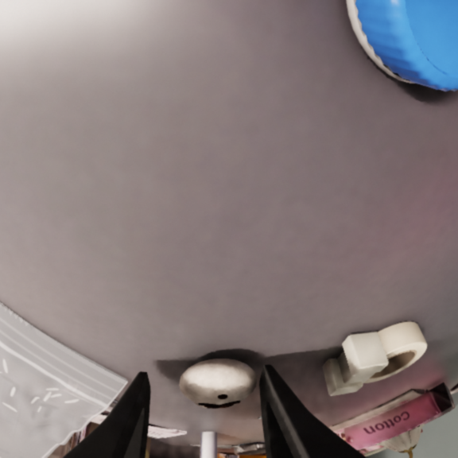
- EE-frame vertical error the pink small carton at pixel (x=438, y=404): Down by 123 mm
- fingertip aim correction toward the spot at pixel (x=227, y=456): Right by 30 mm and down by 249 mm
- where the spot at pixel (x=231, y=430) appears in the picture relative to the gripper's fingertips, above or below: Below
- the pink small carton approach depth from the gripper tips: 8 mm
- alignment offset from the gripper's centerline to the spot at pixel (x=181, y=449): Left by 27 mm and down by 277 mm
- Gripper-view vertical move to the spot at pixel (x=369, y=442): Down
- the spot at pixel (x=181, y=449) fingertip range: 286 mm
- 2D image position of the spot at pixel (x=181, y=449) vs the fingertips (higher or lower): Lower
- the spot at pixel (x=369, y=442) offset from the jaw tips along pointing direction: 14 mm
